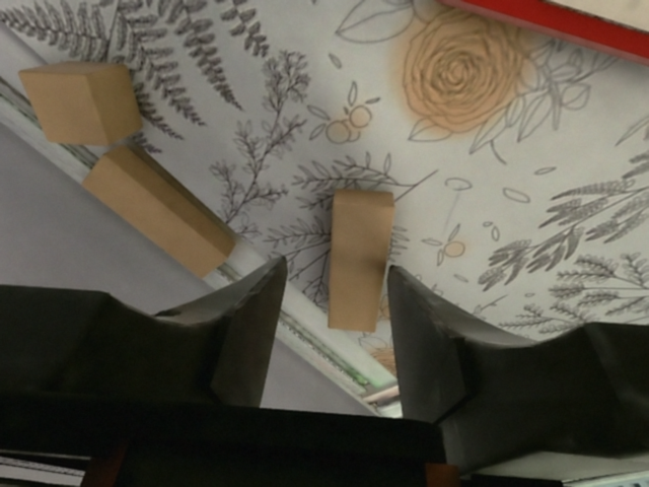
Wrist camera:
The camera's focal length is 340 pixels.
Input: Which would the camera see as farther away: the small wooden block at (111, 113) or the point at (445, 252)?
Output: the point at (445, 252)
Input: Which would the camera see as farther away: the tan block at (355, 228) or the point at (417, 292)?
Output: the tan block at (355, 228)
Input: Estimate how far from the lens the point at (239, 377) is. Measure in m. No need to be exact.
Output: roughly 0.09 metres
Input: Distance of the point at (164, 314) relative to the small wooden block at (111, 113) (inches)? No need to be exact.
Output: roughly 3 inches
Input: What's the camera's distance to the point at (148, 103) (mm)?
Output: roughly 140 millimetres
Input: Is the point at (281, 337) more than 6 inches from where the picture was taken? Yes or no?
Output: yes
